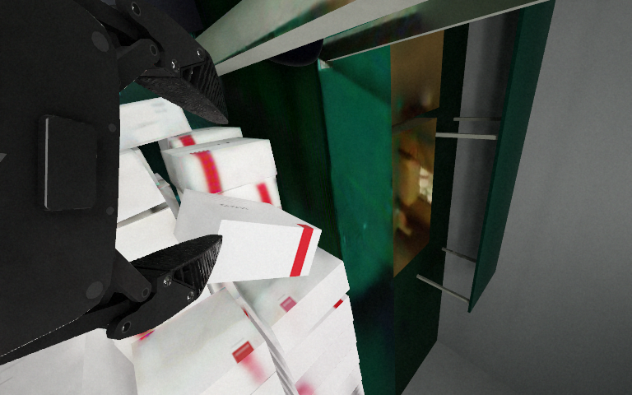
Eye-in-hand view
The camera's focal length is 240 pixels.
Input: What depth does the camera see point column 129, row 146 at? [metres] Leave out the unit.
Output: 0.37
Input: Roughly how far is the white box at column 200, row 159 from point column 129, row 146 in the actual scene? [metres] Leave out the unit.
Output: 0.15
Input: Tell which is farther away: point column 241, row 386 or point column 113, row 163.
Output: point column 241, row 386
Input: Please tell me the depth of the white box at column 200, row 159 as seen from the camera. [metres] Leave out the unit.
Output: 0.32
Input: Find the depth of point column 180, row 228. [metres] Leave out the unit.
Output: 0.29
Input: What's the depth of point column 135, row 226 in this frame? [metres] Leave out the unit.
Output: 0.29
